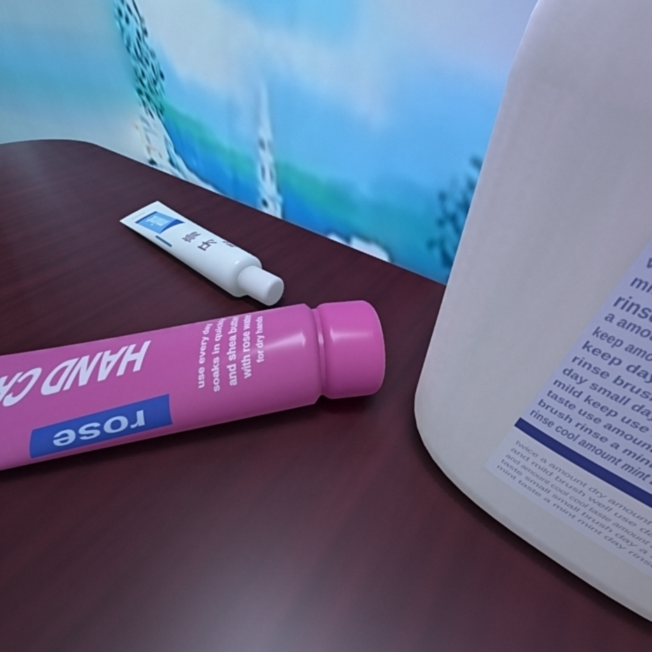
Q: Estimate how far from the lens the white toothpaste tube @ [146, 223] is.
A: 34 centimeters
B: 18 centimeters
C: 9 centimeters
A: B
Q: Depth reading at the spot at [320, 472]?
A: 17 centimeters
B: 10 centimeters
A: B
Q: Estimate how far from the lens the pink tube @ [222, 378] is.
A: 5 centimeters
B: 9 centimeters
A: B
Q: Please determine how far apart the spot at [42, 122] and the spot at [465, 596] are.
A: 97 centimeters
B: 194 centimeters
C: 49 centimeters
A: C
Q: Is the spot at [409, 588] nearer the camera than the spot at [418, 181], or is it the reverse?
A: the spot at [418, 181]
B: the spot at [409, 588]
A: B
